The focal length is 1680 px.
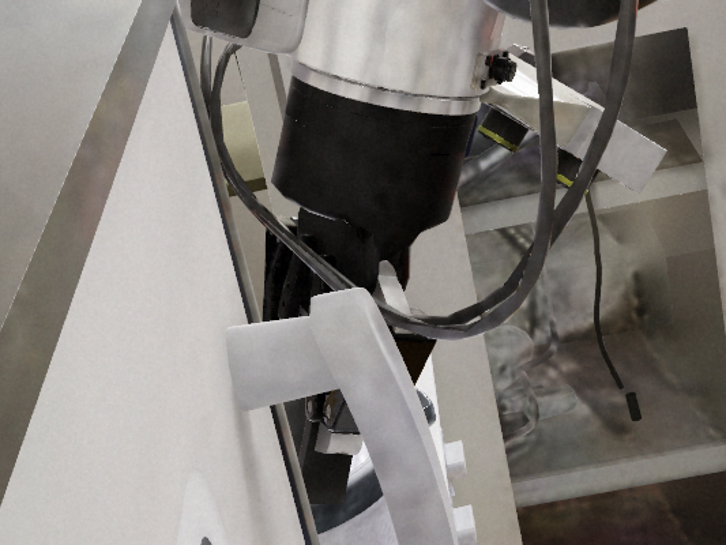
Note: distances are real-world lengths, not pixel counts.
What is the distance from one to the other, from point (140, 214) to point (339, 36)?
406 millimetres

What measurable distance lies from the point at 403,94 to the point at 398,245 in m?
0.06

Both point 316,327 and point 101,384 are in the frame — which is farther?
point 316,327

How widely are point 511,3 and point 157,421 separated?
34.2 centimetres

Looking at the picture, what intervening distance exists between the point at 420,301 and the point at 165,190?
1091 millimetres

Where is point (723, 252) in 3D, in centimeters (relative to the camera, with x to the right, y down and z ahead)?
(28.5, -1.6, 133.1)

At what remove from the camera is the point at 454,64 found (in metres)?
0.64

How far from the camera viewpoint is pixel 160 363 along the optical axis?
22.6 cm

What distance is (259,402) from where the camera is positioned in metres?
0.28

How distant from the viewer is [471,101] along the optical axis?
65.6 cm

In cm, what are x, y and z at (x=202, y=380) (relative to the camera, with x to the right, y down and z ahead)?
(-2.4, 1.6, 25.5)

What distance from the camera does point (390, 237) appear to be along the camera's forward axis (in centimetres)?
65.6

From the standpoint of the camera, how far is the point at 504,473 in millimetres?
1404

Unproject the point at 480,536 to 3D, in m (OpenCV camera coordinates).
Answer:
(0.099, 0.223, 1.427)

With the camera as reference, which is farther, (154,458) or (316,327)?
(316,327)

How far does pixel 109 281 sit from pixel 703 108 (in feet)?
3.69

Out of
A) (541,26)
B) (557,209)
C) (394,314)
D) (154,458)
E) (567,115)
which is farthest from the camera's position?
(567,115)

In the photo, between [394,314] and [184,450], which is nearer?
[184,450]

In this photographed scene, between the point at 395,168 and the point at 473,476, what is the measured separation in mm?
790

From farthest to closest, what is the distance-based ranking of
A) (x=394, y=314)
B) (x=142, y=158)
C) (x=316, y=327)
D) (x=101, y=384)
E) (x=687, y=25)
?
(x=687, y=25) > (x=394, y=314) > (x=316, y=327) > (x=142, y=158) > (x=101, y=384)

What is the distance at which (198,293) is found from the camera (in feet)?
0.87

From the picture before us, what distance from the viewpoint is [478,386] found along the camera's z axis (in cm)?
137.3

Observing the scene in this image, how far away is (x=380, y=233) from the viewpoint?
0.65 meters
